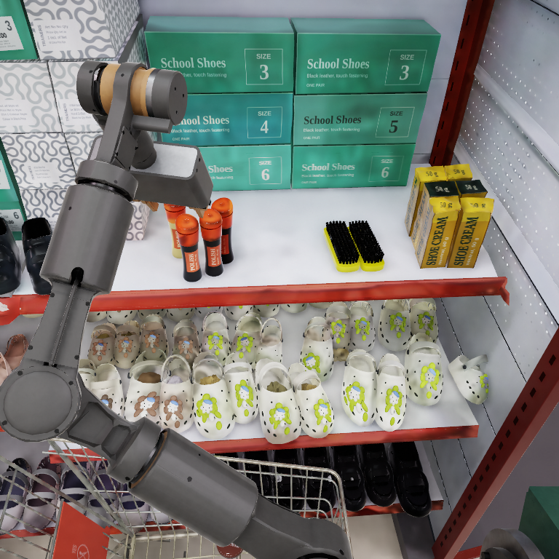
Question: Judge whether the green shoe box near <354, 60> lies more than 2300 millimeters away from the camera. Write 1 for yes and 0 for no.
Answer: 0

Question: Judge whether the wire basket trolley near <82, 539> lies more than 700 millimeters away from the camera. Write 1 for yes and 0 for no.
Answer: 1

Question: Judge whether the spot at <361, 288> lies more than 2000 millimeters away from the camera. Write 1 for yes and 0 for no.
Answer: 0

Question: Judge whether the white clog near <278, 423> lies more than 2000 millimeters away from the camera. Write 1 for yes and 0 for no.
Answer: 0

